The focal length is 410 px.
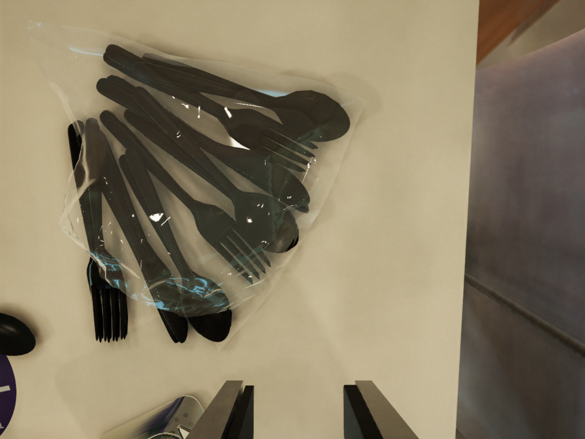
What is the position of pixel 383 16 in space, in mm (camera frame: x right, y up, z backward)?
(63, 139, -285)

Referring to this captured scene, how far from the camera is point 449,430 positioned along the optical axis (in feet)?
1.060

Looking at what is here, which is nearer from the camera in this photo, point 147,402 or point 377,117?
point 377,117

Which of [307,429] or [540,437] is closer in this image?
[307,429]

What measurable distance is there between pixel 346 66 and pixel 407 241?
13.2 centimetres

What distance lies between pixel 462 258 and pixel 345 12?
194 mm

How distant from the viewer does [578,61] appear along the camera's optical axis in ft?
1.843

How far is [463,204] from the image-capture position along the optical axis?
30.1cm

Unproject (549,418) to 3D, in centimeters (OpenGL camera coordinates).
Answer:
(38.5, -29.8, -62.3)

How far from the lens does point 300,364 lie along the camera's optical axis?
31.6 centimetres

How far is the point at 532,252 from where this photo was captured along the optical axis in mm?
660

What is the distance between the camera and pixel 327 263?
0.307 m

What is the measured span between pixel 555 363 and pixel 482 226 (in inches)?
11.90

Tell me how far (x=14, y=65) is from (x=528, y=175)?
69.0 cm

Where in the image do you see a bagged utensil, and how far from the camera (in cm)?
(75, 145), 28.1 cm

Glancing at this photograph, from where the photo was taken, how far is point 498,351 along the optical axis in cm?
77.3

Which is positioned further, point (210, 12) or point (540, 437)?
point (540, 437)

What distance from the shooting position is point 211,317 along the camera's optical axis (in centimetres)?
29.4
